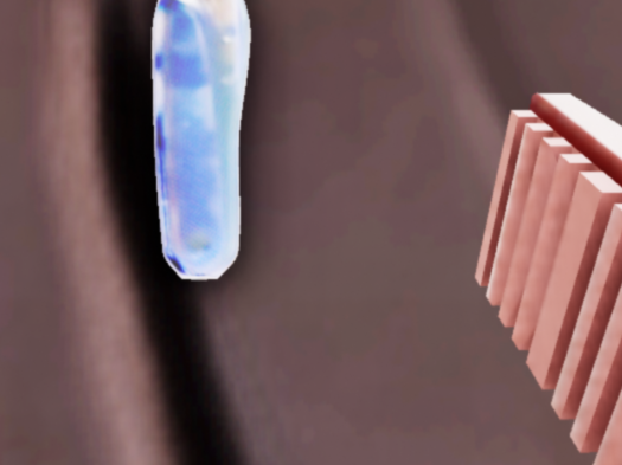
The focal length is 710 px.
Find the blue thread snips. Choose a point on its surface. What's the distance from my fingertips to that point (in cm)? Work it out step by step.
Where the fingertips would meet: at (196, 193), depth ≈ 7.8 cm
Blue thread snips: at (207, 112), depth ≈ 18.9 cm
Ahead = object depth − fingertip depth = 18.9 − 7.8 = 11.1 cm
Right of the fingertips ≈ -0.5 cm
Down from the fingertips ≈ -3.4 cm
Distance = √(ahead² + right² + down²) = √(11.1² + (-0.5)² + (-3.4)²) = 11.6 cm
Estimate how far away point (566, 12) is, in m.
0.21
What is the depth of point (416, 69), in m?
0.21
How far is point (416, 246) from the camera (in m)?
0.20
